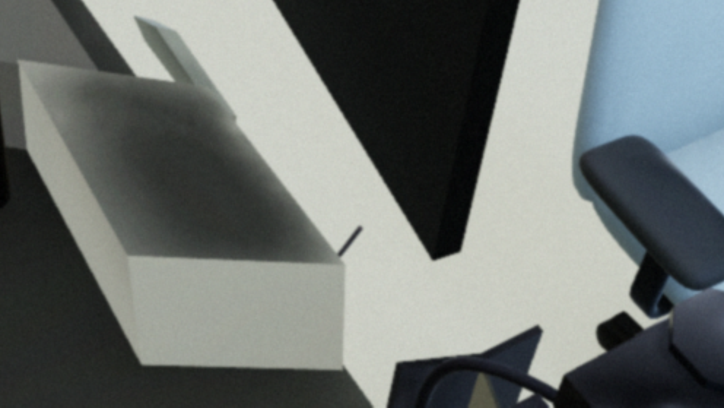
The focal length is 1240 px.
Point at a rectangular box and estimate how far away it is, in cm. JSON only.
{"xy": [216, 263], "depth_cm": 85.6}
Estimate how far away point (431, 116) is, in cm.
81.6
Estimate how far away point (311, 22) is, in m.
0.968
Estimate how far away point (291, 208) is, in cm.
89.4
